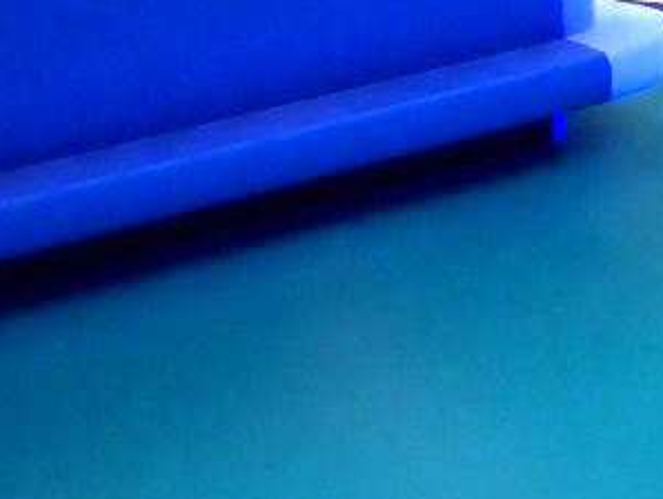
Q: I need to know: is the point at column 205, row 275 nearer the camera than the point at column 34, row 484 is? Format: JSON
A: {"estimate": false}
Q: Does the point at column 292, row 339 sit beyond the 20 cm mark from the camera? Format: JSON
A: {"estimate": false}
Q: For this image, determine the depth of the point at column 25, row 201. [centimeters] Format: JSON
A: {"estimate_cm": 9.5}
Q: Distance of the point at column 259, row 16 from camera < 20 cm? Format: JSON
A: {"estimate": true}
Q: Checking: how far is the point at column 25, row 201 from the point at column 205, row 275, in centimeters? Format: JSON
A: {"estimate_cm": 2.4}
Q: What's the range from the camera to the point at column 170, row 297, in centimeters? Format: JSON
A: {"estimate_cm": 10.6}
